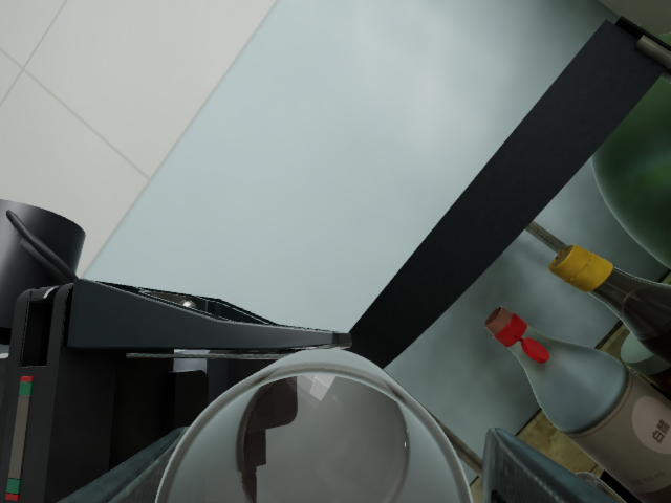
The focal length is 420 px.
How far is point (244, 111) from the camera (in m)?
0.600
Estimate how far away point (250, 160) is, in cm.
59.8
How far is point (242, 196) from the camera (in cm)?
60.0
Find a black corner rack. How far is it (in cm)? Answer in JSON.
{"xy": [482, 206], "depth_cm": 27.7}
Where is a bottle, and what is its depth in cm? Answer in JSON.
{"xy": [605, 387], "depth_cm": 35.0}
